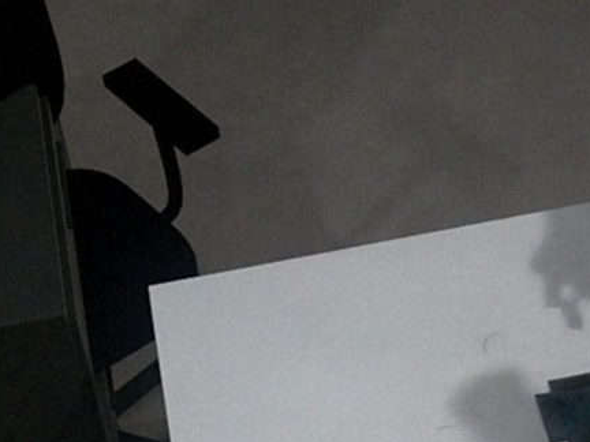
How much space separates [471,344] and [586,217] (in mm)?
322

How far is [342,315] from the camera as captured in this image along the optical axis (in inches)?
169.31

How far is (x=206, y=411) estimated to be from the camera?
4.183 meters

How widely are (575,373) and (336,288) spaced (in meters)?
0.420

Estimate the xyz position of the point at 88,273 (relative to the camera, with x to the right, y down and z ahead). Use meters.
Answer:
(-0.356, 0.090, 4.844)

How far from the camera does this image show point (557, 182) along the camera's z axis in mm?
5616

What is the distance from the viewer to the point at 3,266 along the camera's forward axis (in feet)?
15.018

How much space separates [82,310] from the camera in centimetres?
473.3

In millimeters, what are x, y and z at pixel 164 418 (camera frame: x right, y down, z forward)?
(-244, 368, 5259)

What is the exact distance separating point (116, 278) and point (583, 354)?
38.76 inches

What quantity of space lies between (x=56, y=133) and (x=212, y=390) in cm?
96.9

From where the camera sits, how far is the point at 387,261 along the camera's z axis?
438.0 centimetres

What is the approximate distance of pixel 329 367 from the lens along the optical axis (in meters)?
4.219

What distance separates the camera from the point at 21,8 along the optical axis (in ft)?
15.954

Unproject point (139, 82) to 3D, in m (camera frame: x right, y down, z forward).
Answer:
(-0.267, -0.239, 4.873)

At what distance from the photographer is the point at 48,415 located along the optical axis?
4.615m
